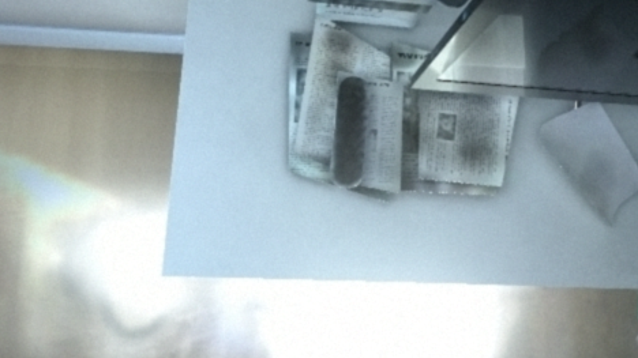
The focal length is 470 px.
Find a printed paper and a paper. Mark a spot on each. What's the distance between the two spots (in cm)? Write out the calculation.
Printed paper: pixel (299, 161), depth ≈ 60.3 cm
Paper: pixel (599, 142), depth ≈ 65.4 cm
Offset in the image plane ≈ 40.8 cm
Depth offset = 65.4 − 60.3 = 5.1 cm
Straight-line distance = √(offset in the image plane² + depth offset²) = √(40.8² + 5.1²) = 41.1 cm
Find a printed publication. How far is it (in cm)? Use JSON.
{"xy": [326, 51], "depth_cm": 61.0}
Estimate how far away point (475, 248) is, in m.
0.637
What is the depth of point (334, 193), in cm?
61.8
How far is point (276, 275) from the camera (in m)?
0.596
